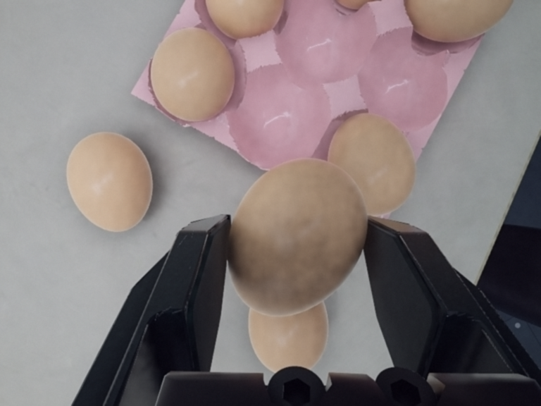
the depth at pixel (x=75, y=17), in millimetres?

Estimated at 207 mm.

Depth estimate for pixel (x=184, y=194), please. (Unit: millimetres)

Roughly 199 mm.

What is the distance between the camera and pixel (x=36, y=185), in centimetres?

Pixel (x=36, y=185) sits about 20.1 cm away.

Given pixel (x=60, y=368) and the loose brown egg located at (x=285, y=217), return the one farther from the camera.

Probably pixel (x=60, y=368).

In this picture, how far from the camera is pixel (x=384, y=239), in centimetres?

About 8.8 cm.

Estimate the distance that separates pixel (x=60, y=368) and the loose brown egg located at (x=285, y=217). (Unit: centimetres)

The distance is about 18.2 cm.

